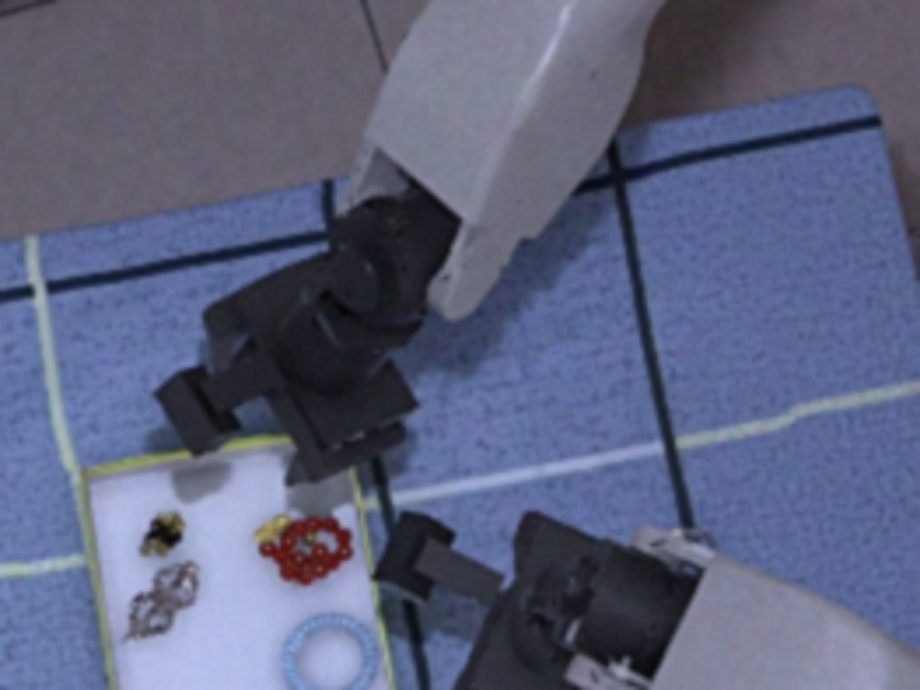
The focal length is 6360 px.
Query: how wide the red bead bracelet at 309,572 is? A rough figure will do.
Result: 4 centimetres
Query: Calculate the distance from the red bead bracelet at 309,572 to the open box at 232,632. A rough figure will do.
Result: 6 centimetres
Query: Range to the red bead bracelet at 309,572? A rough figure will do.
Result: 361 centimetres
